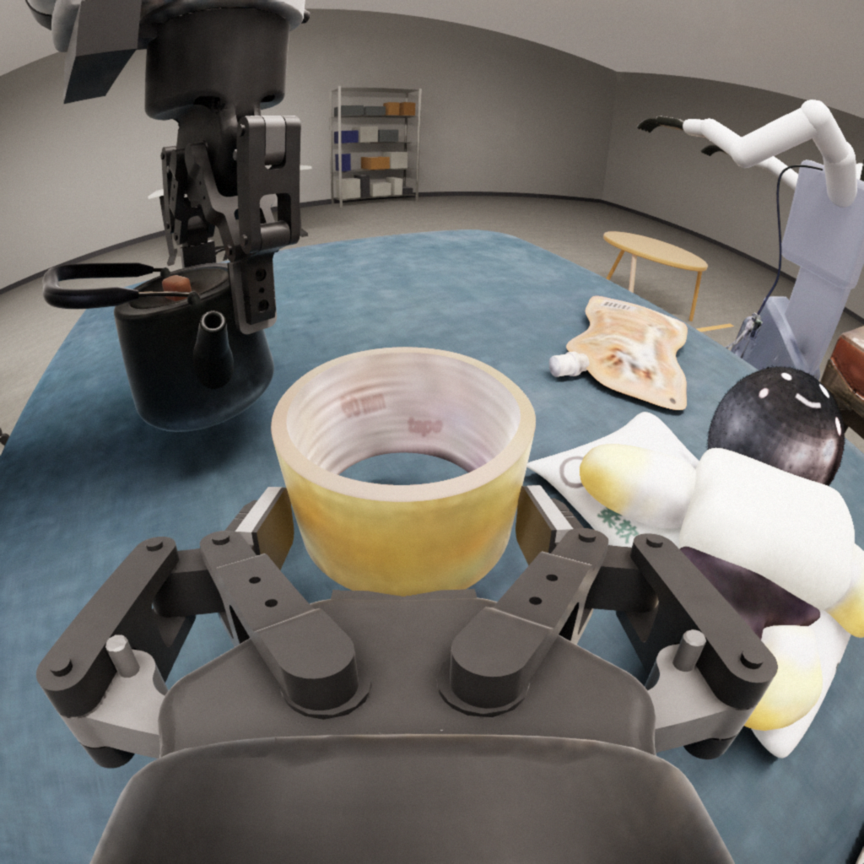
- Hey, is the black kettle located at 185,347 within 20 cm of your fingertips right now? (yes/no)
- Yes.
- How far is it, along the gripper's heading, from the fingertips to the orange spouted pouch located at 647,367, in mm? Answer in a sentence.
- Projected onto the approach axis, the distance from the fingertips to the orange spouted pouch located at 647,367 comes to 157 mm.
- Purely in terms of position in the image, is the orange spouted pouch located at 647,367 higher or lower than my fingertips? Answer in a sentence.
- In the image, the orange spouted pouch located at 647,367 appears higher than the fingertips.
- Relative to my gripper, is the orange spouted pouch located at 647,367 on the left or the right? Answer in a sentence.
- Aligning the TCP with the orange spouted pouch located at 647,367 requires a shift to the right.
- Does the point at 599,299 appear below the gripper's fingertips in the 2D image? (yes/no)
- No.
